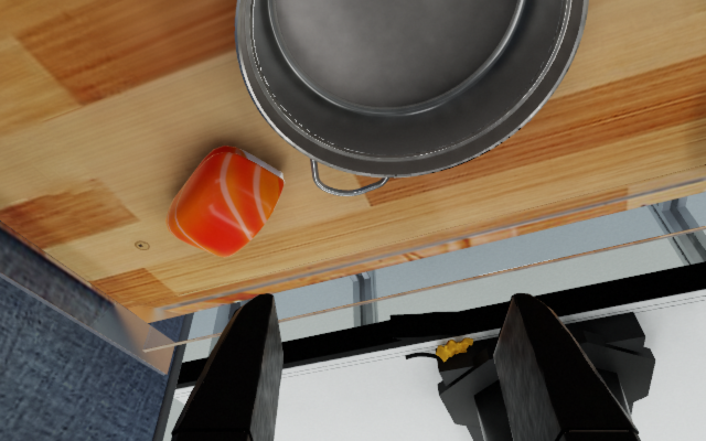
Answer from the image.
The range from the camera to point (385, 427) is 0.47 m.
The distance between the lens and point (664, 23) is 0.17 m.
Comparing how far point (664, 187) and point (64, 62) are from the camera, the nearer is point (64, 62).
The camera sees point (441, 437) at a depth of 0.49 m.
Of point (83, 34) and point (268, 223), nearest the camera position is point (83, 34).
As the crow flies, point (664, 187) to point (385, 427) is 0.35 m.
